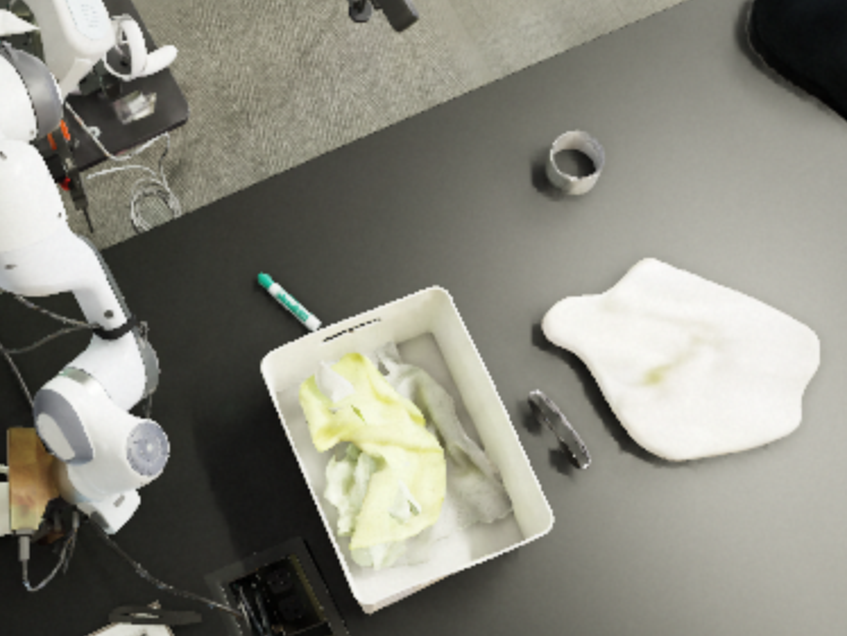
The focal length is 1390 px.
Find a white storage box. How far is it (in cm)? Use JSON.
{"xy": [411, 327], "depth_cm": 208.7}
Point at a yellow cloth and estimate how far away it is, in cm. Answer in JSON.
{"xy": [374, 408], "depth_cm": 198.4}
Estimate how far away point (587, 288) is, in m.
2.155
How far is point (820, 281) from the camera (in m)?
2.158
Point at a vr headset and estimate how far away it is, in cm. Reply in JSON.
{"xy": [62, 23], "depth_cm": 198.5}
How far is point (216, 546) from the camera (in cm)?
202.2
